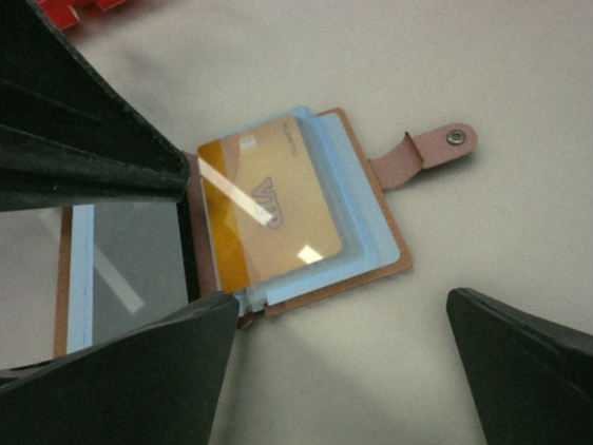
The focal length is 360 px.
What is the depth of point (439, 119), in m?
0.20
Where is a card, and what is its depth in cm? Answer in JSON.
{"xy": [221, 199], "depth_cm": 17.3}
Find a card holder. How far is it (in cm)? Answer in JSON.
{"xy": [325, 180], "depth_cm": 16.8}
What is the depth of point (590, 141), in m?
0.18
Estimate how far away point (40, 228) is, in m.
0.20
